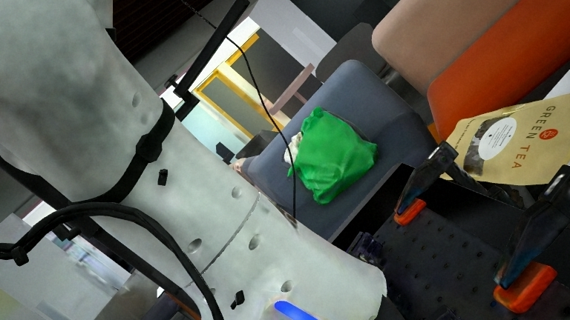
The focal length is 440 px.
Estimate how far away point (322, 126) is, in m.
1.842
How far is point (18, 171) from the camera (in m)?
0.585
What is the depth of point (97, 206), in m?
0.312
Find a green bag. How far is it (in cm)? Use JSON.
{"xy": [320, 162], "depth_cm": 187.7}
